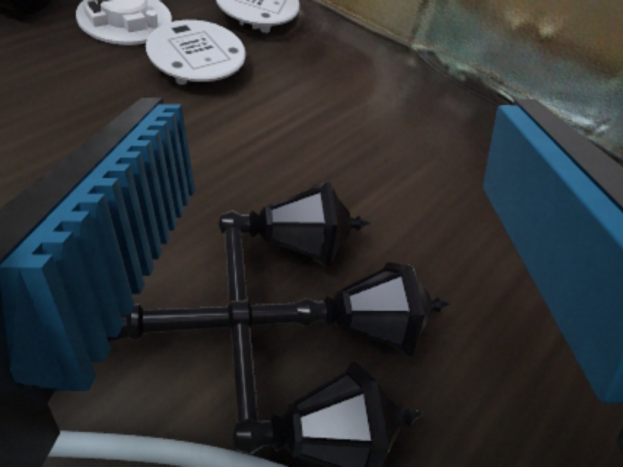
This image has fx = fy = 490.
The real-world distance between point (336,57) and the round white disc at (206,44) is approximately 0.061 m.
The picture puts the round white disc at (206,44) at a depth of 0.203 m.
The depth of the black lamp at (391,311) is 0.130 m.
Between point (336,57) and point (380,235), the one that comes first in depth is point (380,235).
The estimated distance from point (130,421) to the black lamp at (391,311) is 0.071 m.
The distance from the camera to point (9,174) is 0.162 m.
